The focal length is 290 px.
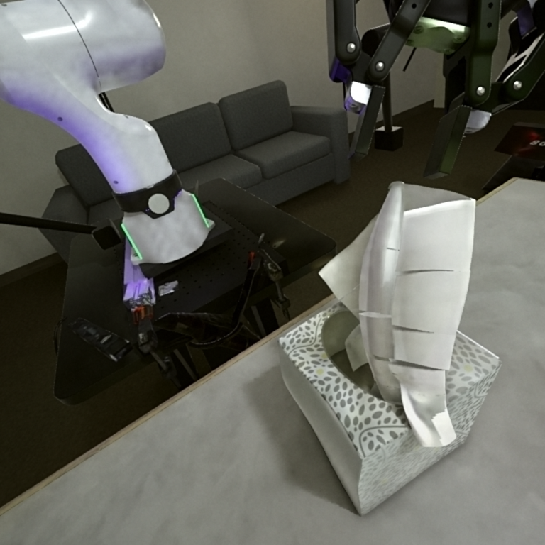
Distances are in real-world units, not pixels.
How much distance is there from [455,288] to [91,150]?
52.3 cm

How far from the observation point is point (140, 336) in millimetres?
443

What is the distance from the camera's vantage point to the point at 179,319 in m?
0.444

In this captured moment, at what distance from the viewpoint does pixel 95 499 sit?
0.969 ft

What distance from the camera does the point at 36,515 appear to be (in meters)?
0.296

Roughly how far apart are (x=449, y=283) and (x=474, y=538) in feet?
0.730

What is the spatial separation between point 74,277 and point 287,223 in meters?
0.585

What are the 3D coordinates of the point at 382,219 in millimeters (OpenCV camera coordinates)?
(70, -34, 183)

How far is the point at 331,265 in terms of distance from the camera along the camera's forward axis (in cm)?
24.7

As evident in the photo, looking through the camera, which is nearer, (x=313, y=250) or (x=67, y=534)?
(x=67, y=534)

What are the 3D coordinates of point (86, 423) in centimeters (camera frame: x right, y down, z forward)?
(-81.3, 65.8, 124.9)

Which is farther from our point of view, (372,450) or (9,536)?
(9,536)

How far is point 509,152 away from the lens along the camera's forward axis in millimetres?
1490

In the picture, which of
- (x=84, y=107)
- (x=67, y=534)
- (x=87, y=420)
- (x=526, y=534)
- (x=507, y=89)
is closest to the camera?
(x=507, y=89)

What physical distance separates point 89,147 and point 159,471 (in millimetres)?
457

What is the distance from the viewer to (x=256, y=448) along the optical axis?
29.9cm

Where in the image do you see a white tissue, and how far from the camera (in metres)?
[403, 329], 0.171 metres

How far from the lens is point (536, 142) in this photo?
1.379 m
